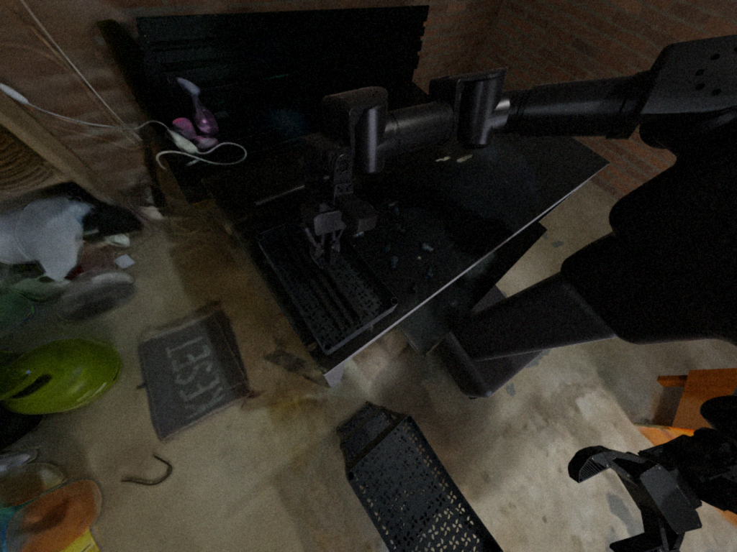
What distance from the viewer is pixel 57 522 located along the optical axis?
0.707 metres

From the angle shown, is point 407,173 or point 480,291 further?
point 480,291

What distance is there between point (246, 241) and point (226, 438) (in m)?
0.919

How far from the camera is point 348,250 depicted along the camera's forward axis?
608mm

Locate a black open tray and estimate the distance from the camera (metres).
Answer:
(378, 285), 0.554 metres

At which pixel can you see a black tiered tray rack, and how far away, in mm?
(407, 472), 542 mm

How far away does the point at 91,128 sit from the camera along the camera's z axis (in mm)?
1032

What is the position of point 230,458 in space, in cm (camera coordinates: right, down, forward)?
(-56.9, 75.6, 95.0)

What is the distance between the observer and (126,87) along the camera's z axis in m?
1.010

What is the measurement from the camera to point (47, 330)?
1.039 meters

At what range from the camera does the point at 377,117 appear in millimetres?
375

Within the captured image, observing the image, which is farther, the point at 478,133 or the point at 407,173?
the point at 407,173

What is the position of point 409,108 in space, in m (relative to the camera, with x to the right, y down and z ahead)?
(0.076, -0.315, 0.433)

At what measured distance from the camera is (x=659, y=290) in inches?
16.39

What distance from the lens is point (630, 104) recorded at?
0.354 meters

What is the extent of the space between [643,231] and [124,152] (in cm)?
194.9

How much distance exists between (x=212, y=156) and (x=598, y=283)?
4.847 ft

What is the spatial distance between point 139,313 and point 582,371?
243.7cm

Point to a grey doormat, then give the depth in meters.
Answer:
[191,385], 1.030 meters

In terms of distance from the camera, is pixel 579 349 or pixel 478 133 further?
pixel 579 349
